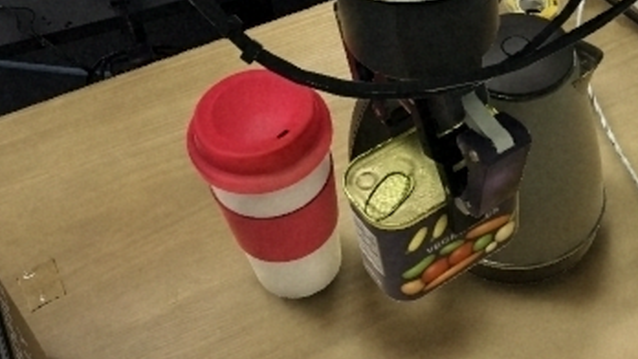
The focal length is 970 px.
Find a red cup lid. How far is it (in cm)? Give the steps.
Location: (263, 119)
Opposite edges: (194, 108), (320, 161)
Size in pixels = √((320 − 194)² + (161 − 108)²) = 137 px
True size ≈ 9.0 cm
Distance = focal length × true size ÷ size in pixels = 970 × 9.0 ÷ 137 = 63.7 cm
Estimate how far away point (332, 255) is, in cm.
73.6
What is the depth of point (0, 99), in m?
2.04
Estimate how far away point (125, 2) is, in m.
0.99
